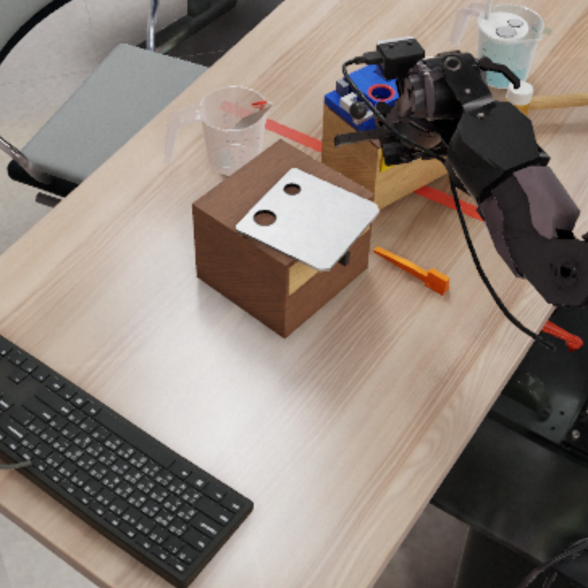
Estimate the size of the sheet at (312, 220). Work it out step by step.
True size: about 12.0 cm
Opposite edges: (263, 197), (355, 241)
Size in the image = sqrt((355 - 263)^2 + (241 - 197)^2) = 102 px
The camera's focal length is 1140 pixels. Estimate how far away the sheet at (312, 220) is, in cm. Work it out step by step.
Distance = focal length * true size / size in the image = 1140 * 12.0 / 102 = 134.1 cm
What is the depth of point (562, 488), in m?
1.419
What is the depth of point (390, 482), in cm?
117.9
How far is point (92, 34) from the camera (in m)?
3.011
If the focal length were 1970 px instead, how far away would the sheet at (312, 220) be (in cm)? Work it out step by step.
Distance = focal length * true size / size in the image = 1970 * 12.0 / 102 = 231.8 cm
